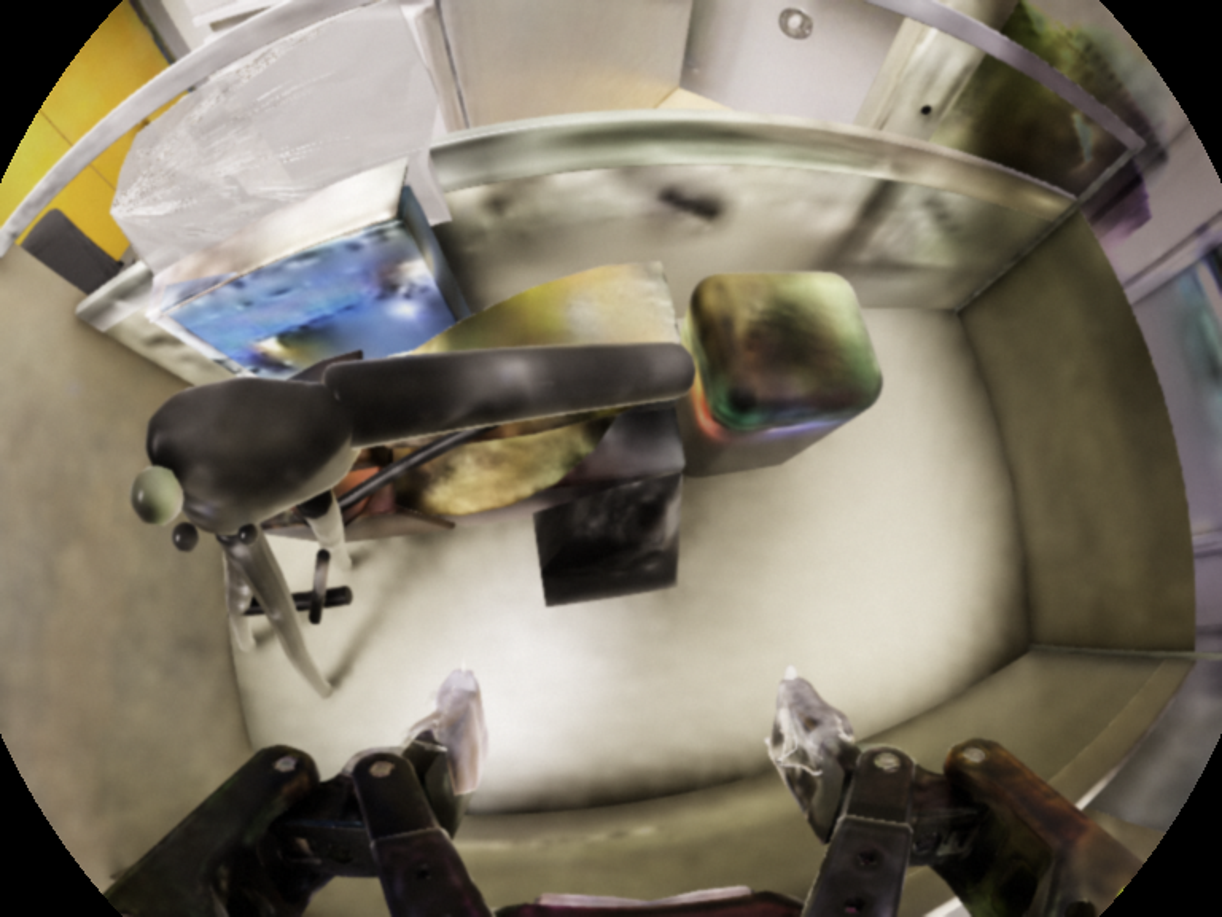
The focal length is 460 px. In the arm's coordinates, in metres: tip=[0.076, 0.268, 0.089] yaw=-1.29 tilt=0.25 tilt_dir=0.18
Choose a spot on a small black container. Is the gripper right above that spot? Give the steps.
Small black container: pixel (592, 550)
Where the gripper would land: (613, 631)
Offset right in the image ≈ -0.011 m
Offset up in the image ≈ 0.046 m
Image right, in the arm's axes = (cos(yaw), sin(yaw)) = (cos(-1.29), sin(-1.29)) = (0.277, -0.961)
Image up, in the arm's axes = (-sin(yaw), cos(yaw)) = (0.961, 0.277)
Move = offset right × image right + offset up × image up = -0.011 × (0.277, -0.961) + 0.046 × (0.961, 0.277) = (0.041, 0.023) m
Target = tip + move = (0.076, 0.268) + (0.041, 0.023) = (0.117, 0.291) m
Length of the move = √(0.041² + 0.023²) = 0.047 m
Lined up (within 0.02 m)? 0.047 ≥ 0.02, so no
